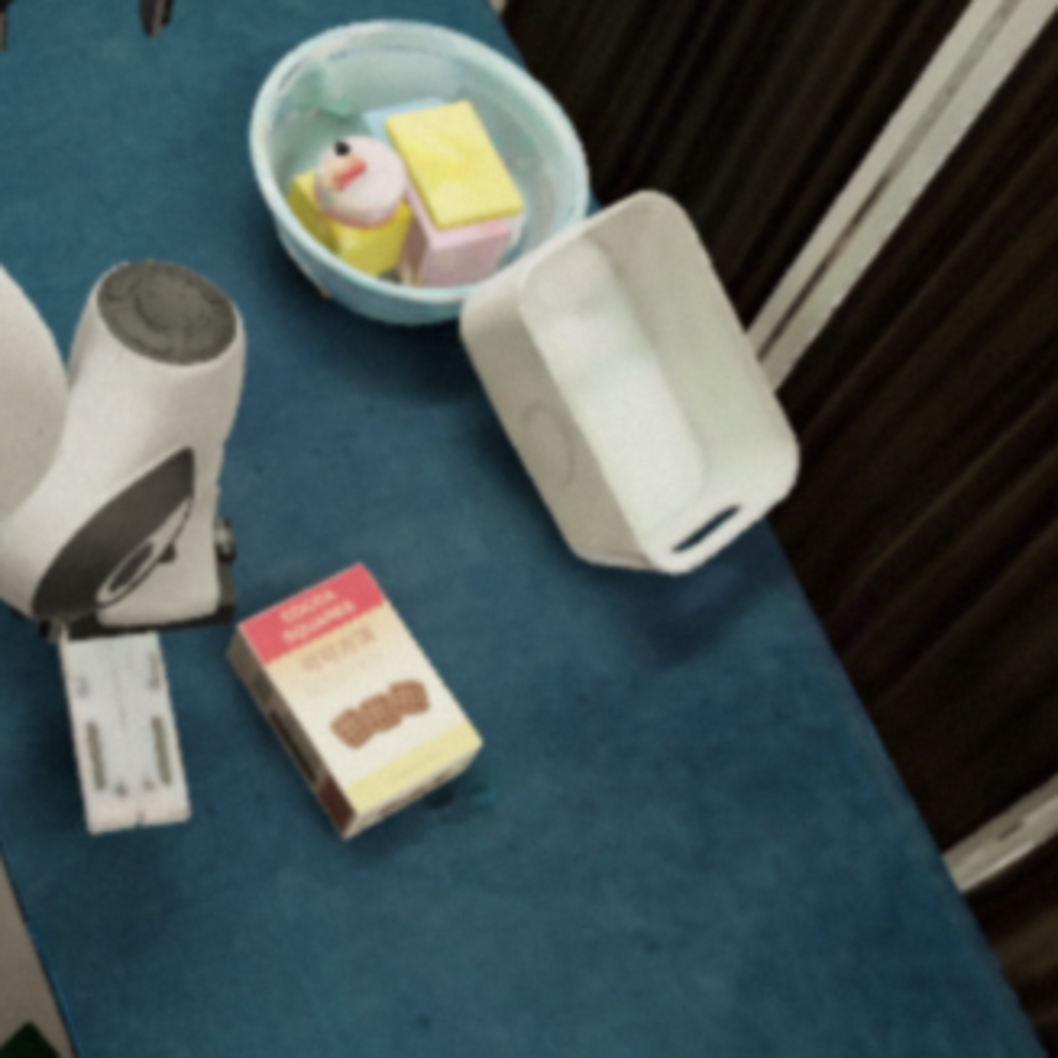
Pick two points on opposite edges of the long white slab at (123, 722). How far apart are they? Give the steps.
Real span ≈ 5.8 cm
Edges: (74, 731), (170, 715)
Span in pixels = √((170 - 74)² + (731 - 715)²) = 97 px
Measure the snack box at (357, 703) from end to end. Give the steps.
Real span ≈ 15.5 cm
Edges: (290, 599), (417, 797)
Span in pixels = √((417 - 290)² + (797 - 599)²) = 235 px
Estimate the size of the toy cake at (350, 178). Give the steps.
Real span ≈ 6.7 cm
Edges: (317, 162), (400, 203)
Span in pixels = √((400 - 317)² + (203 - 162)²) = 93 px
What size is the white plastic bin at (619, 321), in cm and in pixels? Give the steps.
Real span ≈ 25.1 cm
Edges: (553, 236), (711, 553)
Span in pixels = √((711 - 553)² + (553 - 236)²) = 354 px
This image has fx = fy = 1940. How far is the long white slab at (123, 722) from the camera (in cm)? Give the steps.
Depth = focal length · real span / span in pixels = 1940 · 5.8 / 97 = 116.0 cm
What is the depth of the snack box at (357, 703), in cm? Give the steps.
Depth = focal length · real span / span in pixels = 1940 · 15.5 / 235 = 128.0 cm
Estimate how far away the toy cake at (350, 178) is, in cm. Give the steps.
Depth = focal length · real span / span in pixels = 1940 · 6.7 / 93 = 139.8 cm
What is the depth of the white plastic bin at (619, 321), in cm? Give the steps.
Depth = focal length · real span / span in pixels = 1940 · 25.1 / 354 = 137.6 cm
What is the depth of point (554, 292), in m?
1.416
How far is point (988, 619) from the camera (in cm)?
150.7
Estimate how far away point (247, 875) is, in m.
1.238
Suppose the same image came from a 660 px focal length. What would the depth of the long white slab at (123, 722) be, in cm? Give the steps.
Depth = focal length · real span / span in pixels = 660 · 5.8 / 97 = 39.5 cm
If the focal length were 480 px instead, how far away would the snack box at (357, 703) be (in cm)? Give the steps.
Depth = focal length · real span / span in pixels = 480 · 15.5 / 235 = 31.7 cm
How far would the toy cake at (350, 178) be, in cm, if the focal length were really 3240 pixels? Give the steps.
Depth = focal length · real span / span in pixels = 3240 · 6.7 / 93 = 233.4 cm
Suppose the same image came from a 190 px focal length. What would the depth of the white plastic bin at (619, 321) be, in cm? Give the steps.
Depth = focal length · real span / span in pixels = 190 · 25.1 / 354 = 13.5 cm
